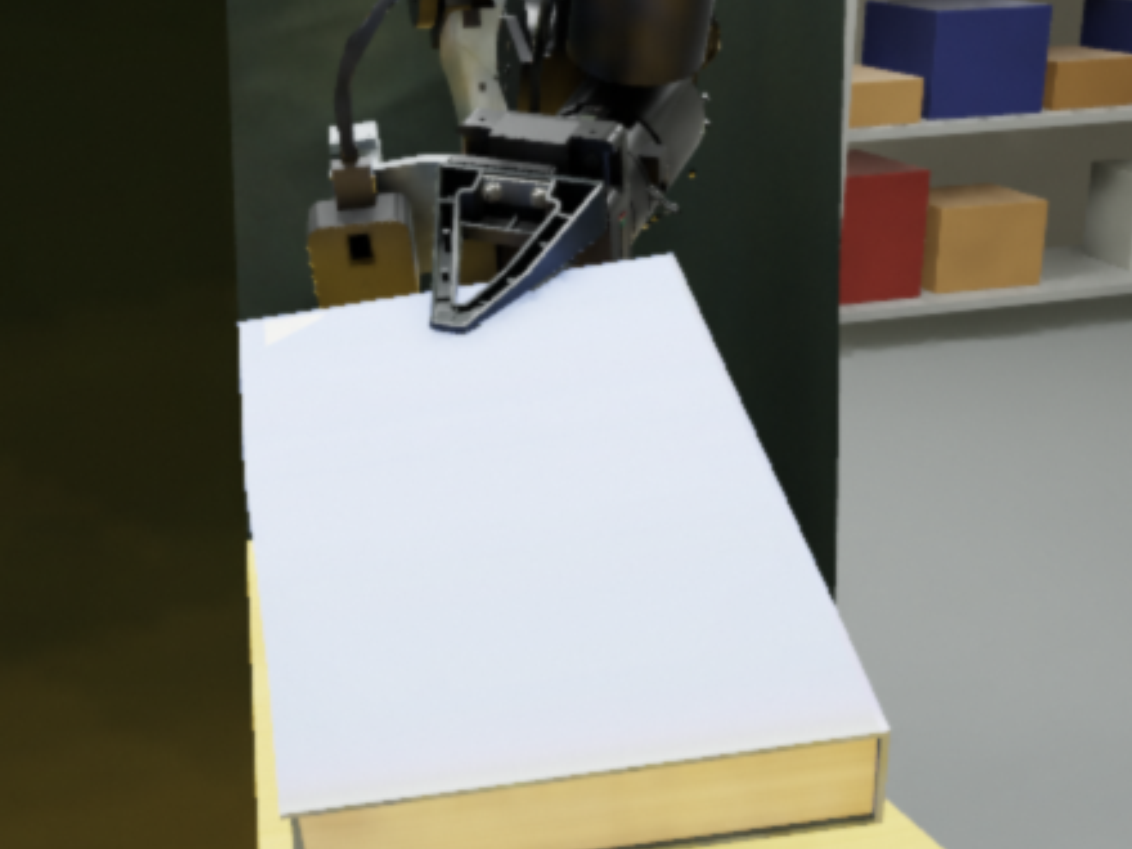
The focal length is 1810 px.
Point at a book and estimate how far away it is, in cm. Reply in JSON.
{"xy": [536, 500], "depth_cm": 56.0}
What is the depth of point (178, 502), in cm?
28.5
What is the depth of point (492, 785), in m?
0.470
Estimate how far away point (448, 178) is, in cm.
69.4
